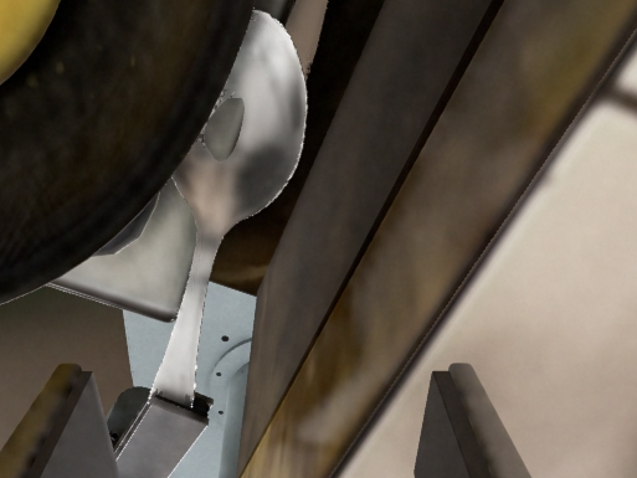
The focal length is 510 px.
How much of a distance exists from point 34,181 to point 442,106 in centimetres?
11.3

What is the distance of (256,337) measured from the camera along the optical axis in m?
0.30

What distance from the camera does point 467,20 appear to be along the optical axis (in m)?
0.15

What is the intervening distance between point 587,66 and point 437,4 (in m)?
0.11

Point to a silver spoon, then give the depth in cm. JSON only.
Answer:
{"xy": [261, 157], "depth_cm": 19.0}

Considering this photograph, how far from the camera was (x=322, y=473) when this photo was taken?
133 millimetres

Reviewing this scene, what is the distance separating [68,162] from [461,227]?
0.321ft

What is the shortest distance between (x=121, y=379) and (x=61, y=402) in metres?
1.32

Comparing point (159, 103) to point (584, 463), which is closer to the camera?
point (159, 103)

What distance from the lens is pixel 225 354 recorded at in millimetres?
802

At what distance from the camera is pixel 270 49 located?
16.9 centimetres

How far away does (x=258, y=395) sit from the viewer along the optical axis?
237 millimetres

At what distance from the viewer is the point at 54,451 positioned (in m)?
0.07

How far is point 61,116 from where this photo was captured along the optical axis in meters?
0.14

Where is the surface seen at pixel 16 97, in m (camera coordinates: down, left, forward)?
(-0.039, 0.084, 0.139)

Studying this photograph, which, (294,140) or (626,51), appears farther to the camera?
(294,140)

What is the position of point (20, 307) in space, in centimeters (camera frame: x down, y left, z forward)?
(16.1, 70.2, 115.6)

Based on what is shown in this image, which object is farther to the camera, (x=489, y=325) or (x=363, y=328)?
(x=363, y=328)
